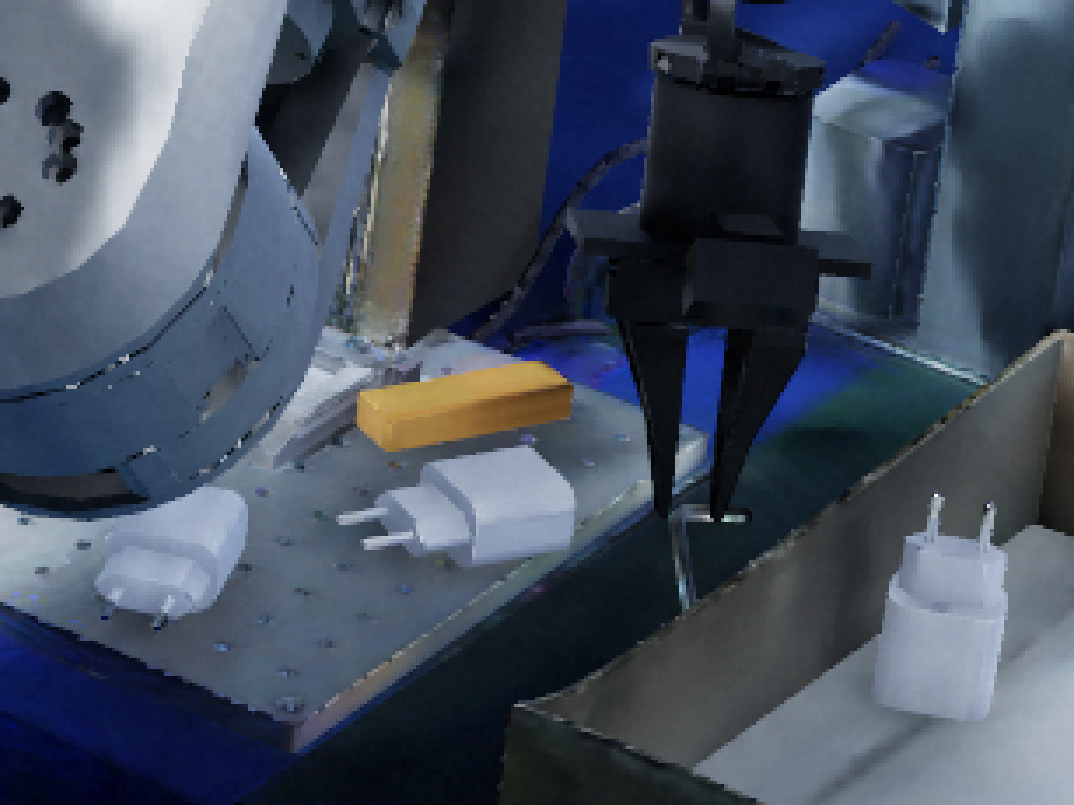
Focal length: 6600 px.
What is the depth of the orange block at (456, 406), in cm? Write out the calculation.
True size ≈ 8.3 cm
Edges: (357, 424), (573, 385)
Size in pixels = sqrt((573 - 357)^2 + (424 - 385)^2) = 219 px
Distance = focal length * true size / size in pixels = 6600 * 8.3 / 219 = 250.1 cm
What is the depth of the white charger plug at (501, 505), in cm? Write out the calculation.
True size ≈ 6.7 cm
Edges: (385, 526), (572, 493)
Size in pixels = sqrt((572 - 385)^2 + (526 - 493)^2) = 190 px
Distance = focal length * true size / size in pixels = 6600 * 6.7 / 190 = 232.7 cm
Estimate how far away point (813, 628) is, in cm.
227.2
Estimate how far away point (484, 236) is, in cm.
249.7
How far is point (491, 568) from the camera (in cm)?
231.8
